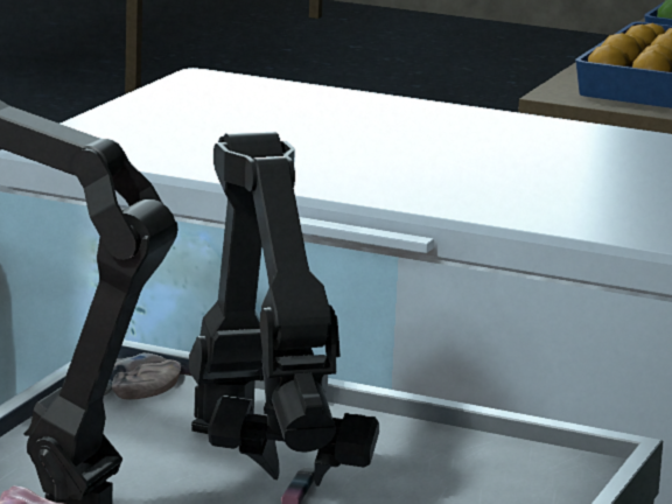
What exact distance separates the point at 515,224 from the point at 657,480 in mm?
439

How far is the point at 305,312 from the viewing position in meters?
2.535

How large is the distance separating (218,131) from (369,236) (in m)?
0.474

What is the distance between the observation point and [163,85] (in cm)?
380.0

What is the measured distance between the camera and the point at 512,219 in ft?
10.375

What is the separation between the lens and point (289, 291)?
2.548m

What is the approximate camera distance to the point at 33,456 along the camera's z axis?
8.278 feet

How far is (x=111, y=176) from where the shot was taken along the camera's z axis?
241.6 centimetres

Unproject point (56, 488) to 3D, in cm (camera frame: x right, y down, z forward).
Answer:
(-29.6, 25.1, 251.3)

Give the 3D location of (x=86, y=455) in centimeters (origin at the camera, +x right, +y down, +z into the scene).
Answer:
(-26.8, 21.9, 254.8)

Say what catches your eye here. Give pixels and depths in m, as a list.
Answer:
- crumpled rag [154, 375]: 3.012 m

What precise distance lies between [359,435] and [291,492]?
0.393 feet

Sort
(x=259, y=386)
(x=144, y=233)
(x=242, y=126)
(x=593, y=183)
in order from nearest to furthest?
(x=144, y=233) < (x=259, y=386) < (x=593, y=183) < (x=242, y=126)

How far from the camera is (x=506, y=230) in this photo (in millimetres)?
3116

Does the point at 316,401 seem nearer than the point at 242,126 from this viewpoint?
Yes

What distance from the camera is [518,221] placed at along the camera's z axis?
10.362 feet

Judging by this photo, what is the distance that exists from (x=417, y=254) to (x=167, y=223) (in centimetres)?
78.5

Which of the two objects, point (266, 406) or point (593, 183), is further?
point (593, 183)
